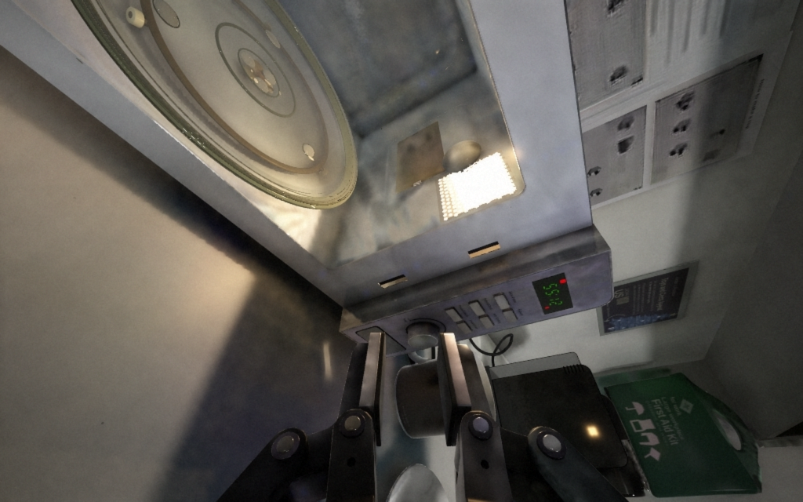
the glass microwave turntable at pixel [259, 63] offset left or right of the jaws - Left by 5.2 inches.
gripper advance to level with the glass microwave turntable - 8.2 inches.
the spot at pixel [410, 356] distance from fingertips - 11.0 inches.
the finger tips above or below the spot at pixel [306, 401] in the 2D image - Above.
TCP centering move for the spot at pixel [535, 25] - Right by 2.2 inches; up by 5.3 inches.
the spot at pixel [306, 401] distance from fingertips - 6.3 inches.
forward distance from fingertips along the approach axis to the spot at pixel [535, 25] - 2.5 inches.
